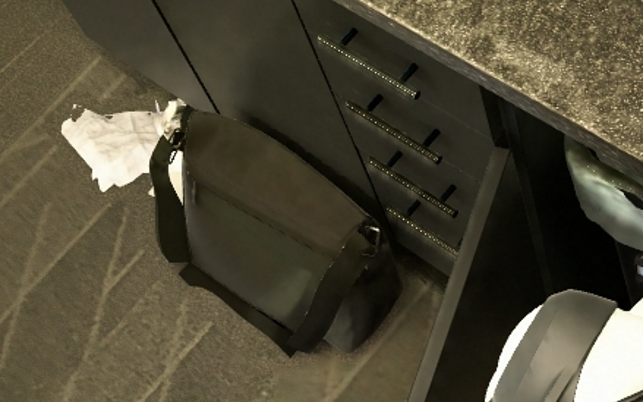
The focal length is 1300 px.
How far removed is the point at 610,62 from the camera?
1.30 meters

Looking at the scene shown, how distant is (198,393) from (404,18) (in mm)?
1013

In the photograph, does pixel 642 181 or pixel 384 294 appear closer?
pixel 642 181

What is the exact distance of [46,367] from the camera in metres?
2.31

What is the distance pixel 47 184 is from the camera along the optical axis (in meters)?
2.51

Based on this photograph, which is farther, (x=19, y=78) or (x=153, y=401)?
(x=19, y=78)

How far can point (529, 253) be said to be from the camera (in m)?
1.67

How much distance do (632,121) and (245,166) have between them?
0.93 m

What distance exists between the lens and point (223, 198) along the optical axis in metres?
2.12

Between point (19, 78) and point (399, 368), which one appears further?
point (19, 78)

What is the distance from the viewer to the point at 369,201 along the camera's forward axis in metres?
2.06

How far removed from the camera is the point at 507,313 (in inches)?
64.02

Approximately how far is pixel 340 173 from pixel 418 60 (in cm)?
59.9

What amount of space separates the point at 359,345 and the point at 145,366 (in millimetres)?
382

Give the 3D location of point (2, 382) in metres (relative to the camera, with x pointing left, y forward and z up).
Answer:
(0.569, 2.316, -0.322)

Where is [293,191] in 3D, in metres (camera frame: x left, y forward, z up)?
(0.044, 2.043, 0.015)

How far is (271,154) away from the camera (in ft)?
6.81

